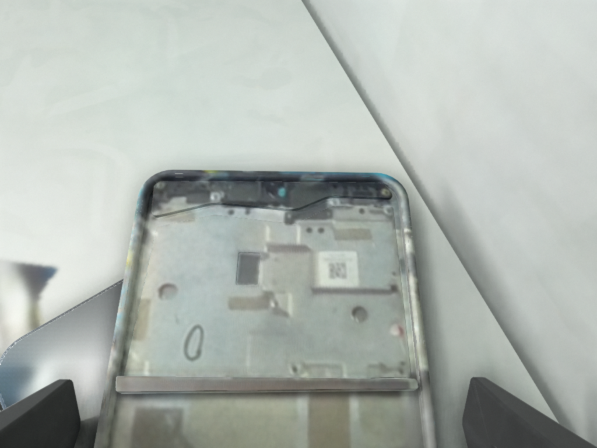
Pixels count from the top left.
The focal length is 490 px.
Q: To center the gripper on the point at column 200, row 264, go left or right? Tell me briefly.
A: Going by the photo, left.
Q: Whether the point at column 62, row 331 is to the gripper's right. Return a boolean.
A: False
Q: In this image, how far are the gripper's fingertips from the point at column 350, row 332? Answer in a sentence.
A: It measures 1.0in.
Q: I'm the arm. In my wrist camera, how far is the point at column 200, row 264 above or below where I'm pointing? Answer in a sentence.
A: Offset is 0.8in up.
